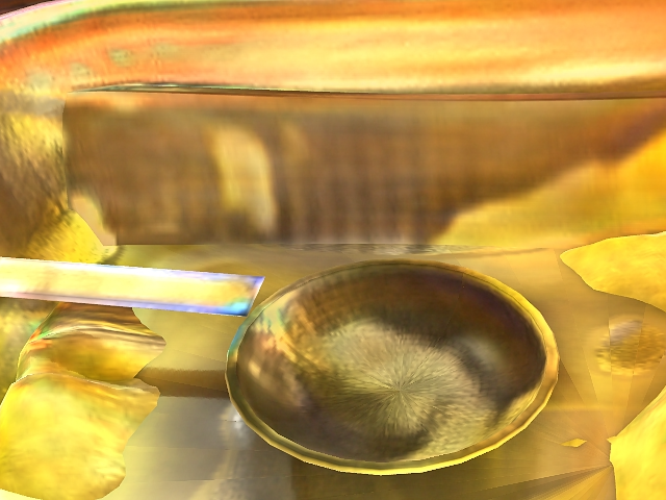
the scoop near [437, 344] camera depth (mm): 218
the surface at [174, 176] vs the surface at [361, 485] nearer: surface at [361, 485]
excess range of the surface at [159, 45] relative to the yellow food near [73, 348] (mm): 33
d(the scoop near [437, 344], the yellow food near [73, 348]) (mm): 74
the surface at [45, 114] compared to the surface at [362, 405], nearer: surface at [362, 405]
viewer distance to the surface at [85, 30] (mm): 255
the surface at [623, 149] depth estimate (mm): 237
